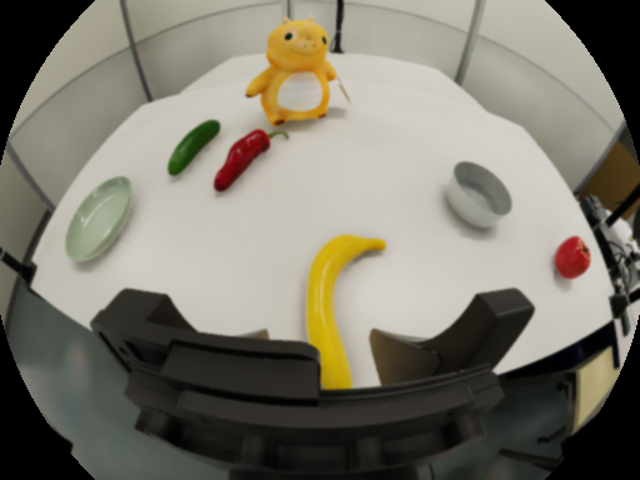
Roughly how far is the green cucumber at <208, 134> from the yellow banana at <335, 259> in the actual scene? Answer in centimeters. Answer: 36.4
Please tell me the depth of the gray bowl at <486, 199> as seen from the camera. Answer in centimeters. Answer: 33.2
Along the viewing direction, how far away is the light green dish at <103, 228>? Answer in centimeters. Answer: 28.6
